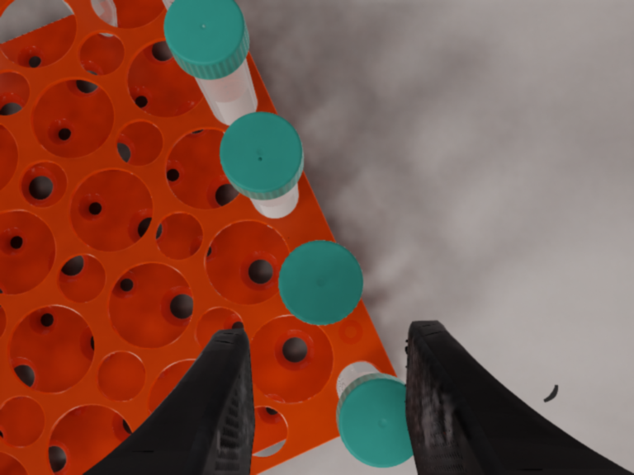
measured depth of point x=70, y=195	21.5cm
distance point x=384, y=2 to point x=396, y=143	6.8cm
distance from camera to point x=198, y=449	7.8cm
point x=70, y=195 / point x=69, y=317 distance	6.7cm
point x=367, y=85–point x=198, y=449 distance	22.7cm
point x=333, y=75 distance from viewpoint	28.1cm
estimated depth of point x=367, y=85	28.0cm
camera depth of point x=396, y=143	27.7cm
